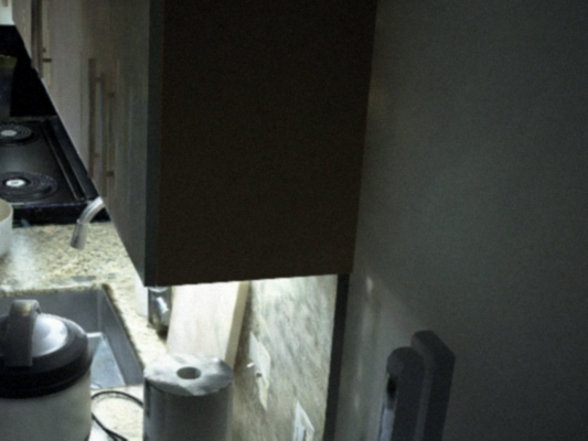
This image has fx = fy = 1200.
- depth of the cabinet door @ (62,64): 2.36 m.
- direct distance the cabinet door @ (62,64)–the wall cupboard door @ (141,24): 0.76 m.
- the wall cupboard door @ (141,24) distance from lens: 1.64 m.
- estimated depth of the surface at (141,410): 2.52 m.
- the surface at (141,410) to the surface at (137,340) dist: 0.31 m.
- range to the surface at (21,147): 3.81 m.
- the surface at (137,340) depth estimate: 2.81 m.
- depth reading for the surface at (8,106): 4.08 m.
